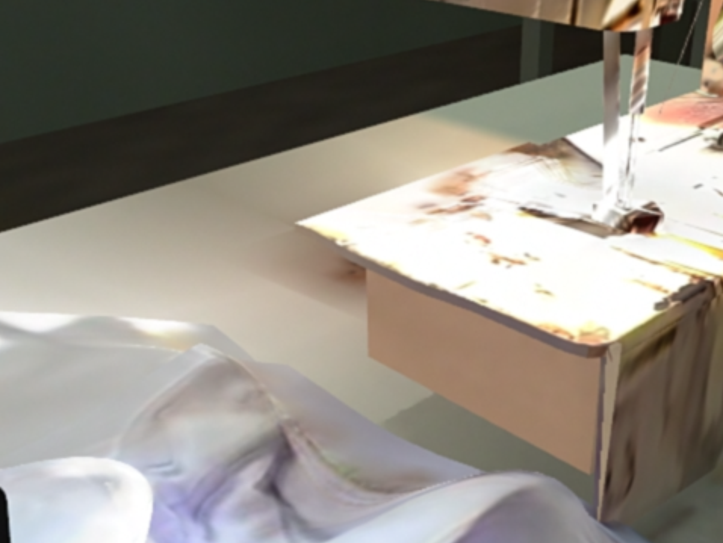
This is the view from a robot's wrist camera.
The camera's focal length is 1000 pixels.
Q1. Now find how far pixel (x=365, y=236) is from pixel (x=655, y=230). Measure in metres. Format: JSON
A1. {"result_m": 0.111}

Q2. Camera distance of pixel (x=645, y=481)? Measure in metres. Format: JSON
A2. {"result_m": 0.340}

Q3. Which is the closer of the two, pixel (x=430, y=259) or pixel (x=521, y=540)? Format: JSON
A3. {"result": "pixel (x=521, y=540)"}

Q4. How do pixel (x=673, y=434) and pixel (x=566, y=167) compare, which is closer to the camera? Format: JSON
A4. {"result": "pixel (x=673, y=434)"}

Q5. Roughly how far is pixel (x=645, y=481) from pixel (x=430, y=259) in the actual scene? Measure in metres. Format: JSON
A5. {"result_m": 0.108}

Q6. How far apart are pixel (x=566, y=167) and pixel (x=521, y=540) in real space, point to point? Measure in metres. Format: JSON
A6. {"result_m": 0.206}

